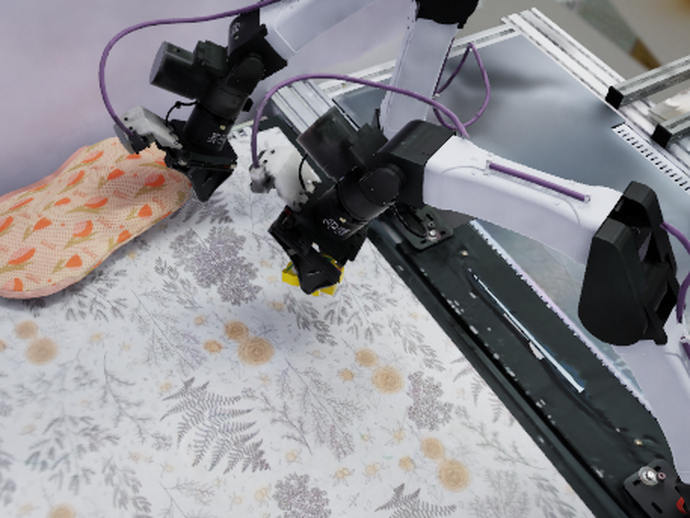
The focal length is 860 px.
From the viewpoint of this photo, the peach patterned bag near (x=74, y=216) is 114.7 cm away.
The range from the camera to the point at (x=2, y=68) is 113.5 cm.
Of the point at (x=437, y=237) and the point at (x=428, y=61), the one nearer the lens is the point at (x=428, y=61).
The point at (x=307, y=255) appears at a camera distance of 99.2 cm.
From the camera, the point at (x=110, y=98) is more distant than the point at (x=38, y=373) by 22.0 cm.
The range from the camera to the point at (x=240, y=440) is 101.7 cm.
The distance separating the point at (x=428, y=61) and the peach patterned bag near (x=74, y=216) is roughly 50.9 cm.
